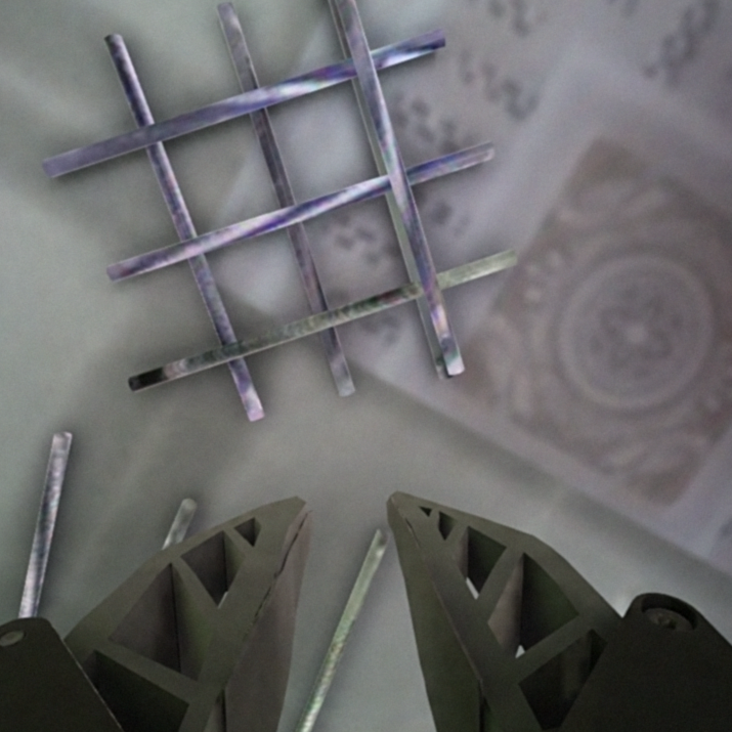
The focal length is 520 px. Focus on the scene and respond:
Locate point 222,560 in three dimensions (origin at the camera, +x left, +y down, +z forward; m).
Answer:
(0.027, 0.036, 0.099)

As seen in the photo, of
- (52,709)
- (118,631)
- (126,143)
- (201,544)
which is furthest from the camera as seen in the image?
(126,143)

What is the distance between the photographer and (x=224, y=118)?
5.41 inches

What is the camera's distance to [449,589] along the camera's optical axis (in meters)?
0.07

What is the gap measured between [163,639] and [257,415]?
0.269 ft

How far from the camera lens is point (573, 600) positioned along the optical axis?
7.2cm

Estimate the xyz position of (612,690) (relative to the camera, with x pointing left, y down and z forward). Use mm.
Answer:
(-23, 30, 49)

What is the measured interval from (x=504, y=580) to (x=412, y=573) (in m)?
0.02

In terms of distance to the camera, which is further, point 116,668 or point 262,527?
point 262,527

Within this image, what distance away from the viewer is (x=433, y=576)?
7.8cm

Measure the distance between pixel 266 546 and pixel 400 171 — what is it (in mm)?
98

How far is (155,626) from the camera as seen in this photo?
0.259 ft

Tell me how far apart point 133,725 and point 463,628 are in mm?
41

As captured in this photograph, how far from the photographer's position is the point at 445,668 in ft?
0.22

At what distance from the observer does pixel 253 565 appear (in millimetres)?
82

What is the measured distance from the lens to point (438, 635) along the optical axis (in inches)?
2.76

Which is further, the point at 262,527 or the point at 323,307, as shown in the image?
the point at 323,307
